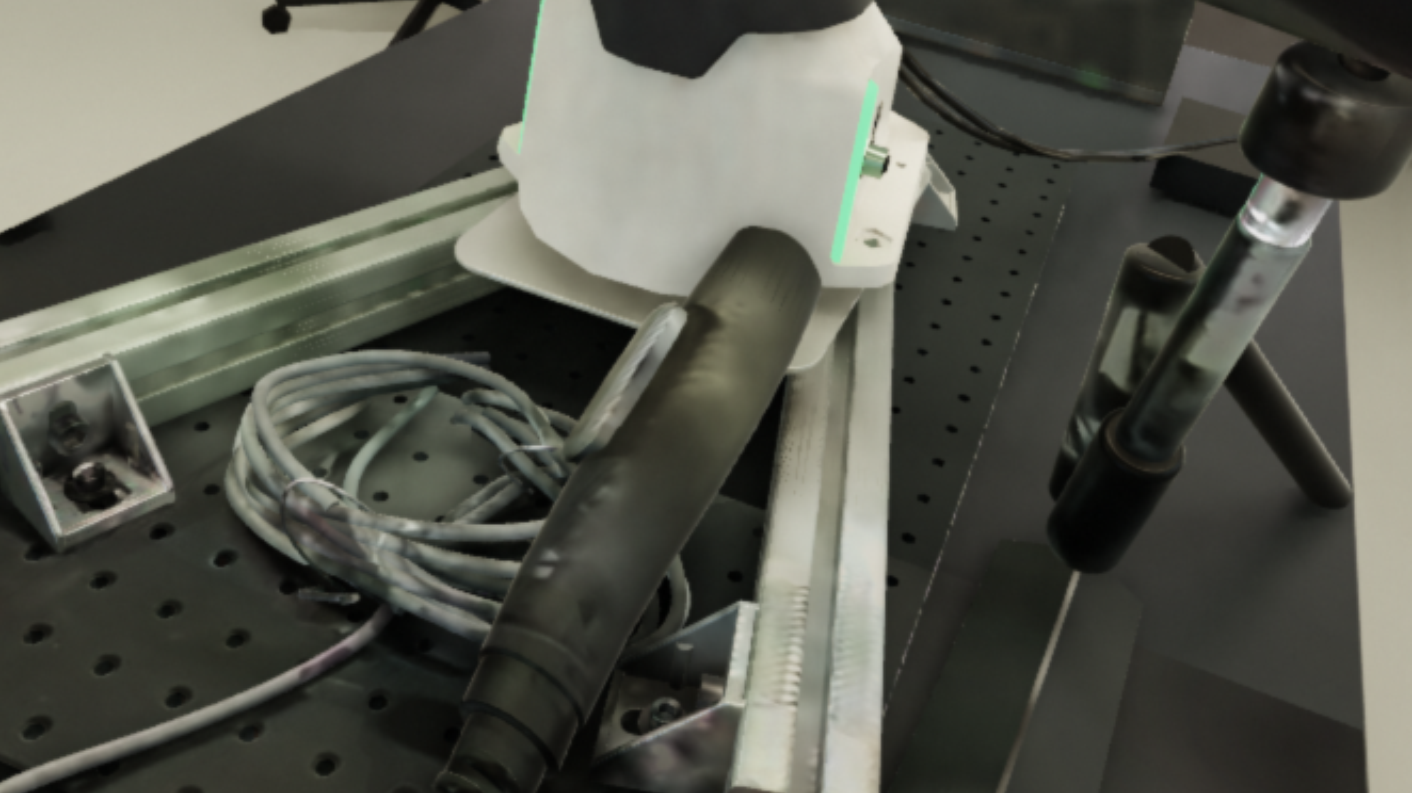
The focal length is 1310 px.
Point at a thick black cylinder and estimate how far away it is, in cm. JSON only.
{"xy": [692, 357], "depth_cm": 44.1}
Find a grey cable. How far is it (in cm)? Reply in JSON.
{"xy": [252, 463], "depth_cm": 41.7}
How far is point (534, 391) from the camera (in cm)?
53.4
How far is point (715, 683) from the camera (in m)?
0.382
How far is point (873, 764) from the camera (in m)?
0.351
